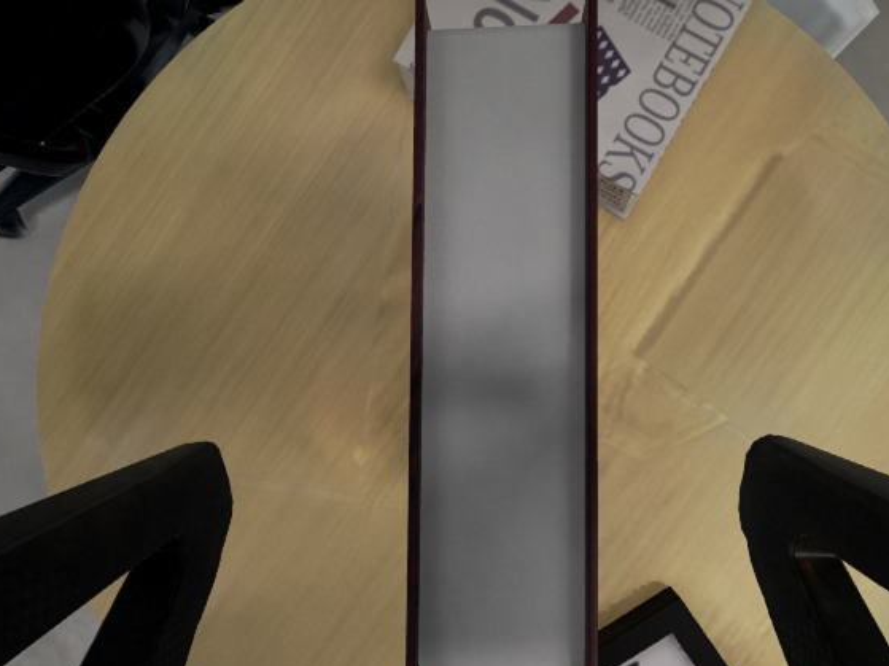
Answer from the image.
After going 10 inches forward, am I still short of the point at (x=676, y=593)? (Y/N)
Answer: N
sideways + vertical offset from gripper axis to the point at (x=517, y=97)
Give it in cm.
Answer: 0.9 centimetres right; 4.9 centimetres up
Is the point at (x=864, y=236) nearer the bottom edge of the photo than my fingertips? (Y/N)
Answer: N
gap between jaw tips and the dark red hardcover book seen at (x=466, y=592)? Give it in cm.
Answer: 4.9 centimetres
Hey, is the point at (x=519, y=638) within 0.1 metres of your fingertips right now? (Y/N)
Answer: Y
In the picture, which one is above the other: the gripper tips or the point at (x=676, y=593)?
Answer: the gripper tips
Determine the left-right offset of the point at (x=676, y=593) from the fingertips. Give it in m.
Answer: 0.125 metres right
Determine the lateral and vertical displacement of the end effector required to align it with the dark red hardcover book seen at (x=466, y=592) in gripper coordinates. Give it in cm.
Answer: 0.3 centimetres left; 4.8 centimetres down
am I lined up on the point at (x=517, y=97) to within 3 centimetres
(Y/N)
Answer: N
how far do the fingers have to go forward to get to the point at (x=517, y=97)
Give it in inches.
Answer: 3.0 inches
